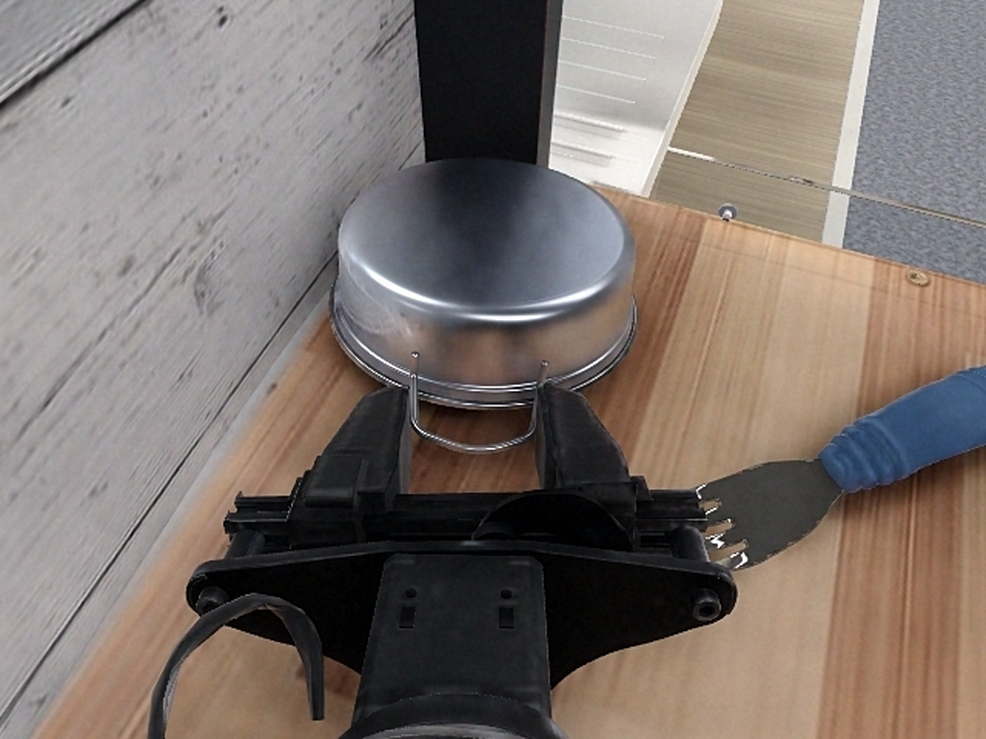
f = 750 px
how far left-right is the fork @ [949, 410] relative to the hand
0.134 m right
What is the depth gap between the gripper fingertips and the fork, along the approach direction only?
0.012 m
